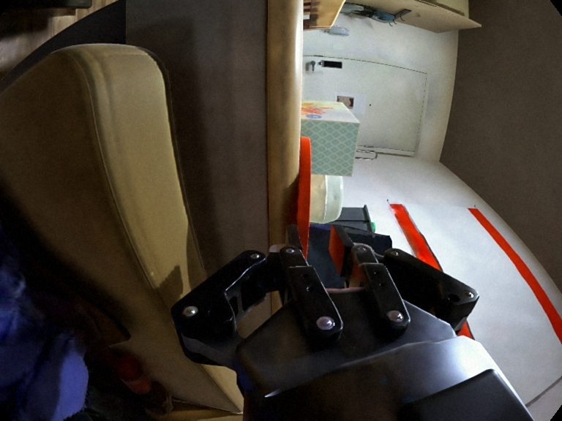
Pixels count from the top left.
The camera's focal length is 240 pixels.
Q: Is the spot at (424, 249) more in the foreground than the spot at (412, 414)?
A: No
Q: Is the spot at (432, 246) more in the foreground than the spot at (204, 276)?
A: No
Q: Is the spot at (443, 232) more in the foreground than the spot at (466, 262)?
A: No
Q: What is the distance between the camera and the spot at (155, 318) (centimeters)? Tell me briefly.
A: The depth at the spot at (155, 318) is 13.8cm.
